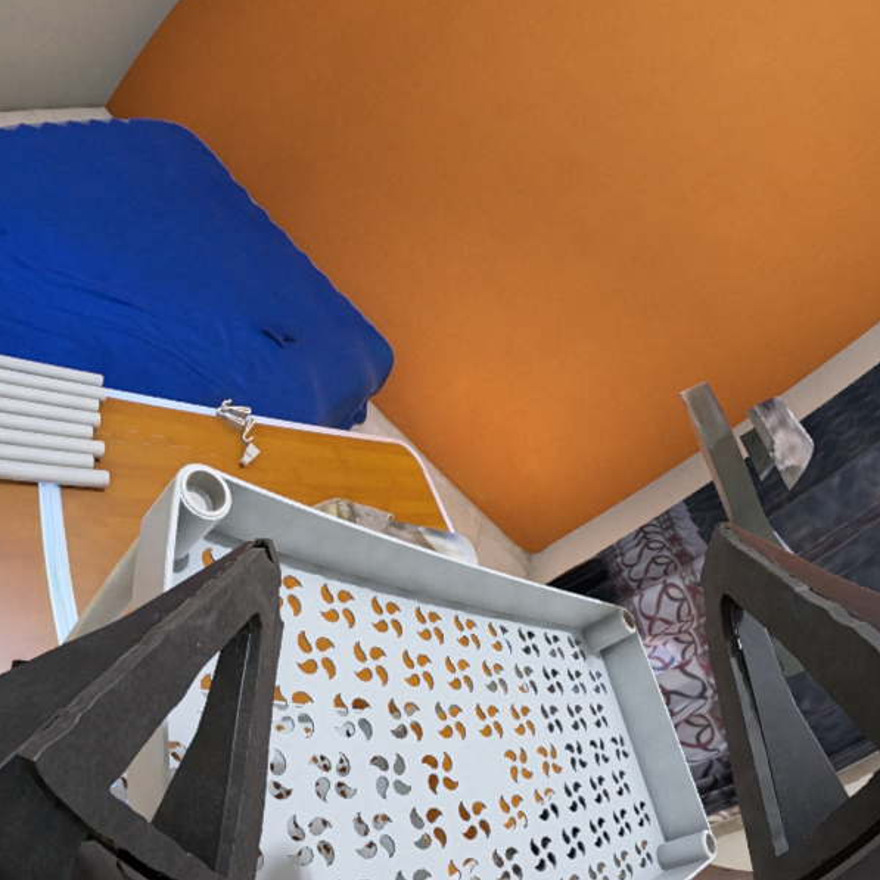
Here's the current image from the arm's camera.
The Euclidean distance from the gripper fingertips to the perforated tray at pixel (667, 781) is 32cm.
The Euclidean distance from the gripper fingertips to the spot at pixel (86, 622) is 24cm.
The Euclidean distance from the gripper fingertips to the spot at pixel (759, 470) is 36cm.
The Euclidean distance from the gripper fingertips to the spot at pixel (327, 582) is 16cm.
